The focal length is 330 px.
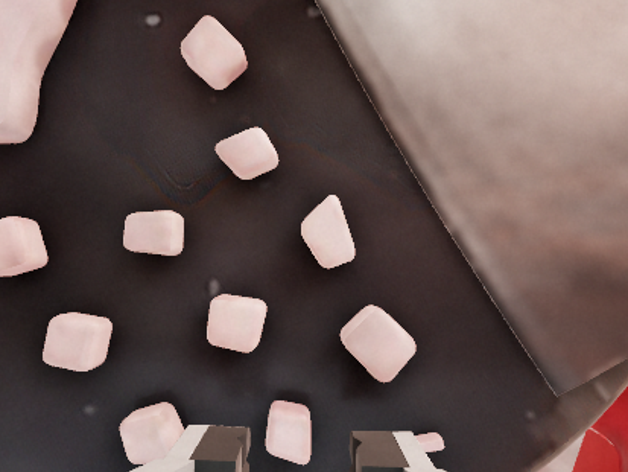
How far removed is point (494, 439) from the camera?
0.107m

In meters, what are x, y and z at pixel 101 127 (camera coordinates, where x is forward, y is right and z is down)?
(0.113, -0.073, -0.037)

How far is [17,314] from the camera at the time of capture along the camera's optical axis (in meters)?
0.106

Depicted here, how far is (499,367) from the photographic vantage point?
109 mm

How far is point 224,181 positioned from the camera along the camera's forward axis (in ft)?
0.368

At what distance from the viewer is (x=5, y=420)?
0.102 m

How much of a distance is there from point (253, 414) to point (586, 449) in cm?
68.6

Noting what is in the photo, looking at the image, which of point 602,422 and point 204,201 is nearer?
point 204,201

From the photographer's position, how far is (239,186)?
112mm

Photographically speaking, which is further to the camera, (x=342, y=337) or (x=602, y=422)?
(x=602, y=422)

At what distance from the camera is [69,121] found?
11.3 centimetres

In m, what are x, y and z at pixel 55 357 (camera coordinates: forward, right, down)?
(0.095, -0.077, 0.036)

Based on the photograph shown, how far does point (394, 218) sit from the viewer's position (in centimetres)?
11.3

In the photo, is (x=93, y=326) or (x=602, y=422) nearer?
(x=93, y=326)

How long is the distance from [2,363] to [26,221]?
4.8cm

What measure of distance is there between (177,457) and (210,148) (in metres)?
0.089

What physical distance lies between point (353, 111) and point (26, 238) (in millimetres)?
112
